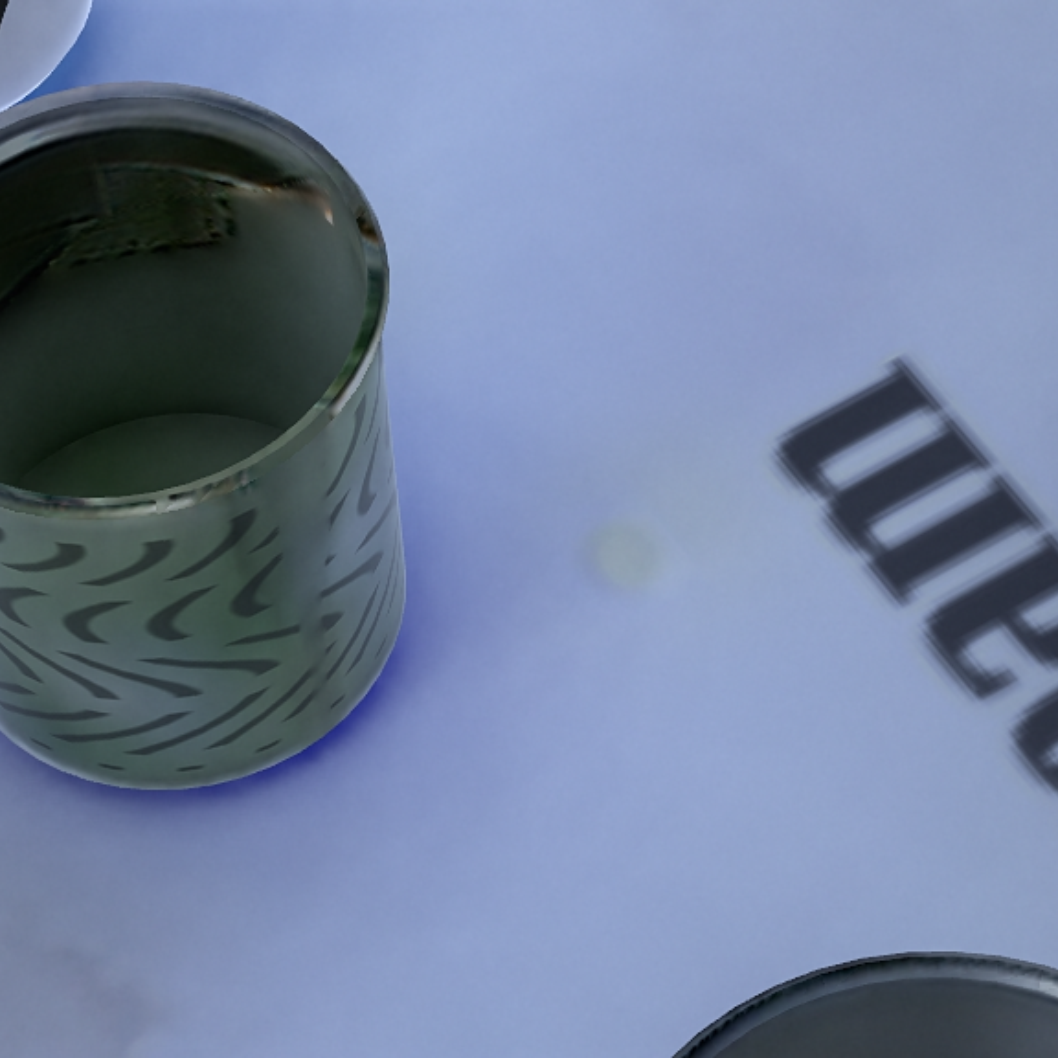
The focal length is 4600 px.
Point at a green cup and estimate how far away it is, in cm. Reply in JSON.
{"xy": [151, 566], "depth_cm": 62.9}
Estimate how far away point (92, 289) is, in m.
0.689
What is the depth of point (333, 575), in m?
0.653
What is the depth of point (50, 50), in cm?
74.4
